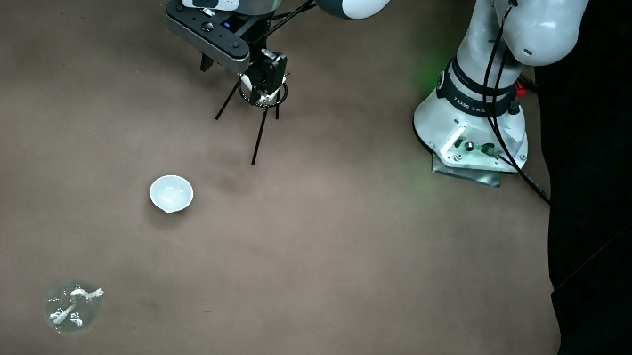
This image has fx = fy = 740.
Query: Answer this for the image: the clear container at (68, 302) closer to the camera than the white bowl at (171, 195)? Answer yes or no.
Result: yes
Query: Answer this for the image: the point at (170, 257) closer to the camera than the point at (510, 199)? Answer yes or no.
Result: yes
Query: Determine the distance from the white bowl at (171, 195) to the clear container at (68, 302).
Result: 26.9 cm
